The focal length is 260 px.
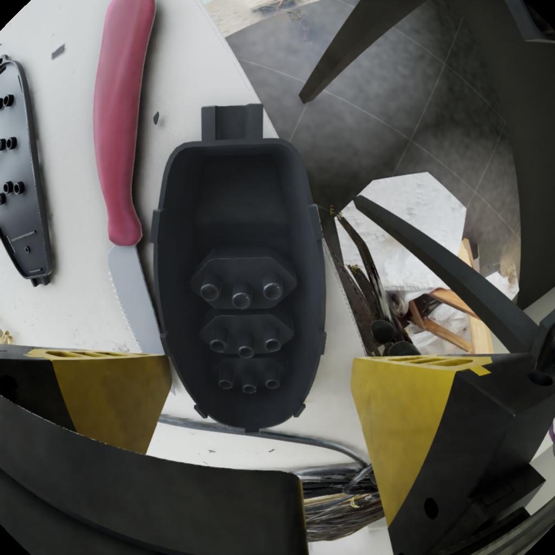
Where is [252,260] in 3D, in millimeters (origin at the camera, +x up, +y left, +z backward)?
(6, 9, -89)

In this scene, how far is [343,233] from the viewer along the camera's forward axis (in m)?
1.045

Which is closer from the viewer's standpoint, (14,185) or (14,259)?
(14,185)

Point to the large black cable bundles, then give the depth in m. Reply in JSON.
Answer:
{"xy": [367, 289], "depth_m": 0.913}

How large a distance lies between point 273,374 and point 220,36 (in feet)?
0.460

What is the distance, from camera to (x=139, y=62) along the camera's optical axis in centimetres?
5.7

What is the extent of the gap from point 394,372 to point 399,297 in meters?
1.097

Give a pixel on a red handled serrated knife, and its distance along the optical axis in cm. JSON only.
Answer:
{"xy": [117, 149], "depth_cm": 7.1}

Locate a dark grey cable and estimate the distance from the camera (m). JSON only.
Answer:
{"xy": [210, 427], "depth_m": 0.162}

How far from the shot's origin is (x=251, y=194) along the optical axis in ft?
0.270

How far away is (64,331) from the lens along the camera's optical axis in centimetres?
12.3

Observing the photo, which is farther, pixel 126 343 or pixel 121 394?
pixel 126 343

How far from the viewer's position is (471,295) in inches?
13.42

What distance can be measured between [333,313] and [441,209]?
1131 mm

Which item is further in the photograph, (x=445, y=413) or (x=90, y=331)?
(x=90, y=331)

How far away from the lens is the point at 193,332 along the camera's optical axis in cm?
10.7

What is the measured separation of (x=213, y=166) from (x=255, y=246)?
3.4 cm

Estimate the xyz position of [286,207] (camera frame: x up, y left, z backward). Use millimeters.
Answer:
(24, -3, -86)

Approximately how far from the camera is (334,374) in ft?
0.466

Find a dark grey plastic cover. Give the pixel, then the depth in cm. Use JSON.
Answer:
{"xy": [256, 314], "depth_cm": 10.0}

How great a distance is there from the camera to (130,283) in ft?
0.335
